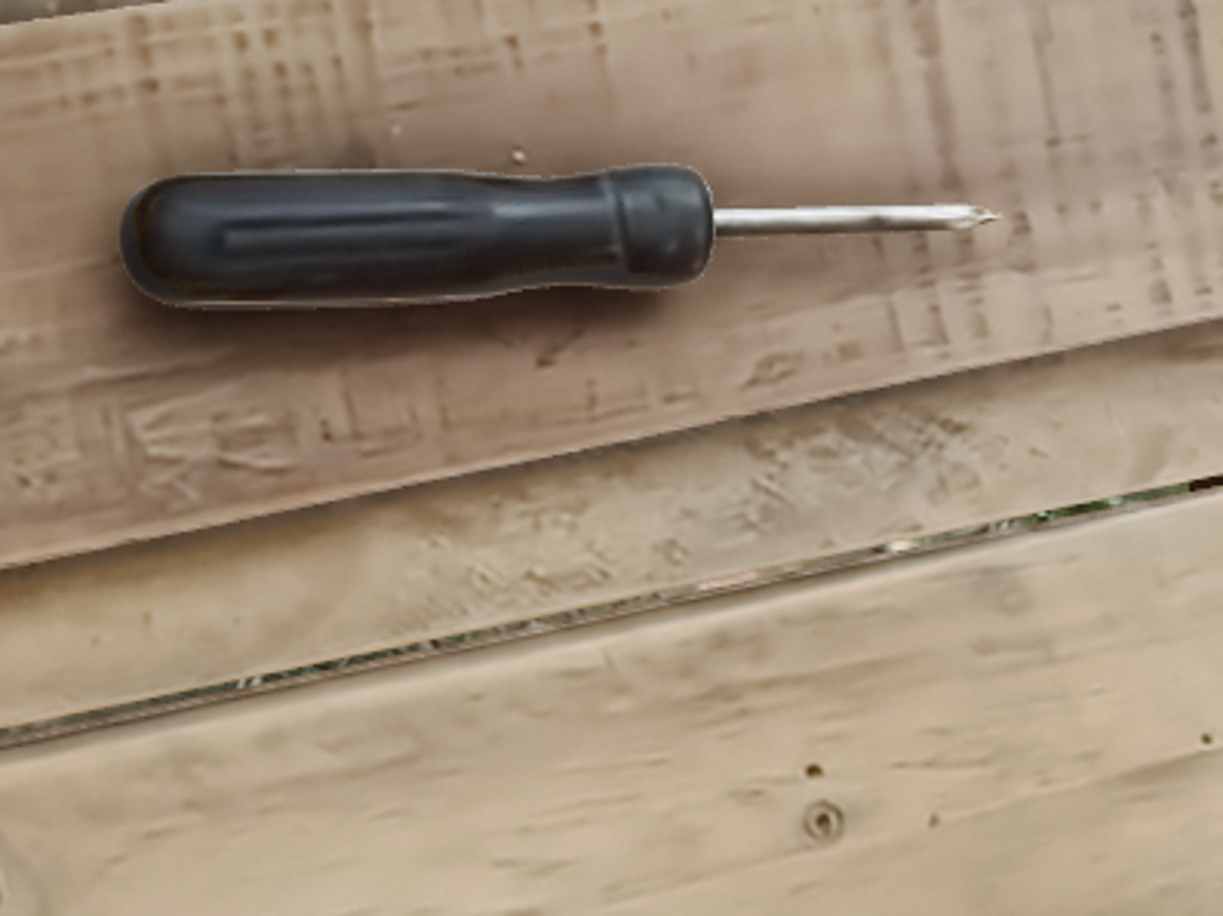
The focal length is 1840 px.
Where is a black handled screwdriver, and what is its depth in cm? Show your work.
Pixel: (649, 232)
Edges: (119, 243), (977, 225)
Apparent span = √((977 - 119)² + (243 - 225)²) = 858 px
Physical span ≈ 13.8 cm
Distance = focal length · physical span / apparent span = 1840 · 13.8 / 858 = 29.6 cm
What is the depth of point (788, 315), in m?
0.303
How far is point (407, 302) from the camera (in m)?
0.280
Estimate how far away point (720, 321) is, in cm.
30.0
